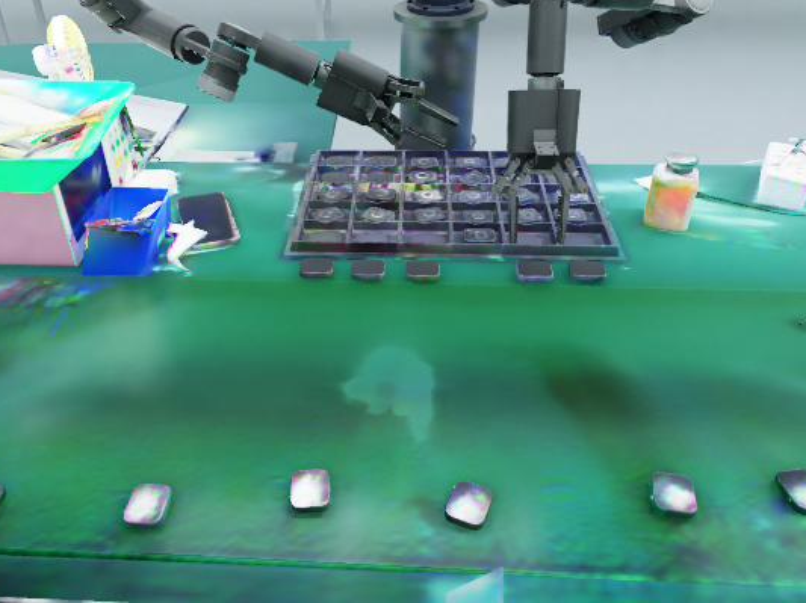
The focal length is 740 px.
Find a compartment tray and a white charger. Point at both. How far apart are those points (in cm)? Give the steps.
Compartment tray: pixel (325, 236), depth ≈ 113.5 cm
White charger: pixel (794, 170), depth ≈ 115.1 cm
Difference across the image ≈ 73.4 cm
Depth difference = 115.1 - 113.5 = 1.6 cm
Distance = sqrt(difference across the image^2 + depth difference^2) = sqrt(73.4^2 + 1.6^2) = 73.4 cm
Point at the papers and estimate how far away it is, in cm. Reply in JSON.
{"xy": [0, 109], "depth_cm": 109.1}
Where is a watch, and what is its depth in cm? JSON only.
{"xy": [433, 271], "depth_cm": 103.1}
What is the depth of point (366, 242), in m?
1.086
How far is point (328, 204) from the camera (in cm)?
119.7
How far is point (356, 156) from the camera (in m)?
1.350
